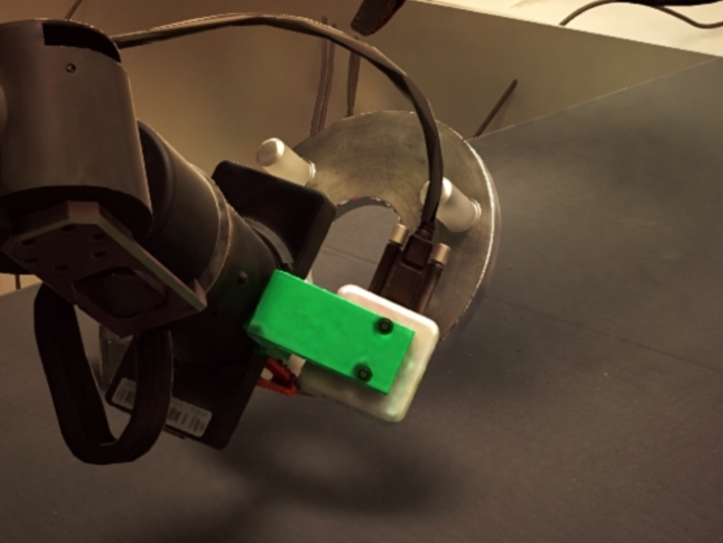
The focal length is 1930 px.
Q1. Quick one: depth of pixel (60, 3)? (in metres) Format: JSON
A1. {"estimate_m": 2.48}

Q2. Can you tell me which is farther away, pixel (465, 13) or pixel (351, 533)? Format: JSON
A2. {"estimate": "pixel (465, 13)"}

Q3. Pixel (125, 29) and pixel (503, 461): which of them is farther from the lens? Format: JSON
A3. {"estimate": "pixel (125, 29)"}

